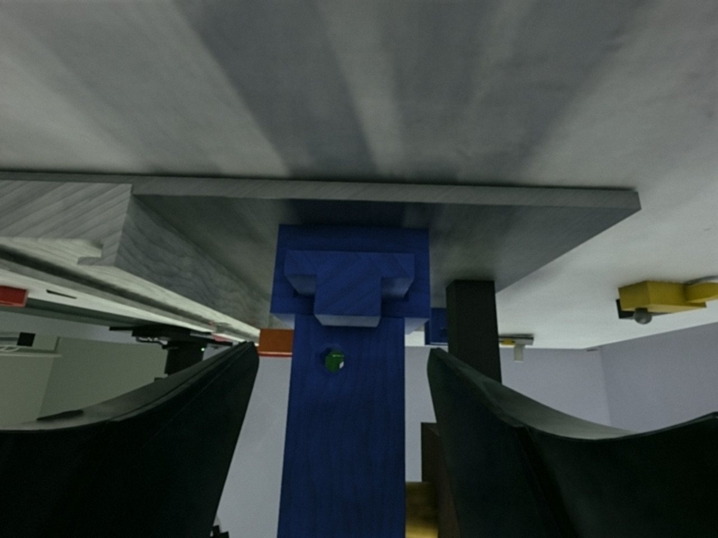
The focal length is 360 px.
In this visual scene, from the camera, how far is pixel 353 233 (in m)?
0.142

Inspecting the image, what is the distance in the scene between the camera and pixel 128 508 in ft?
0.228

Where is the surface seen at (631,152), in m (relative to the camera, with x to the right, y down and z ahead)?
(0.080, -0.034, 0.105)

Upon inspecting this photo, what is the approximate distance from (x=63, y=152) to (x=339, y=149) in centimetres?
8.9

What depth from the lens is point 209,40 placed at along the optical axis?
0.073m

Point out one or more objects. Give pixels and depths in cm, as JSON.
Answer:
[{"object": "yellow angular block", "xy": [649, 298], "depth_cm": 22.8}, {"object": "blue post", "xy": [351, 449], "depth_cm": 11.7}]

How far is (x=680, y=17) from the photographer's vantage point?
0.066 m

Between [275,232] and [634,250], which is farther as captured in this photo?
[634,250]

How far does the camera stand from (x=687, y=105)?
0.086 metres

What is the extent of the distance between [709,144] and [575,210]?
0.036 metres

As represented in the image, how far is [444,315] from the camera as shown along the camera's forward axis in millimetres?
304

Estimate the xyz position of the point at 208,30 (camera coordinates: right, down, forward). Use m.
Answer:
(-0.030, -0.048, 0.071)

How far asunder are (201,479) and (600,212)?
152mm

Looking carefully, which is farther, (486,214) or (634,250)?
(634,250)

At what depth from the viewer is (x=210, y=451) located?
105mm

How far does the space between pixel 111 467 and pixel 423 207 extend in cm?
10.7

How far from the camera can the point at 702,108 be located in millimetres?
87

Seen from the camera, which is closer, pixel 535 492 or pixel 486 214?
pixel 535 492
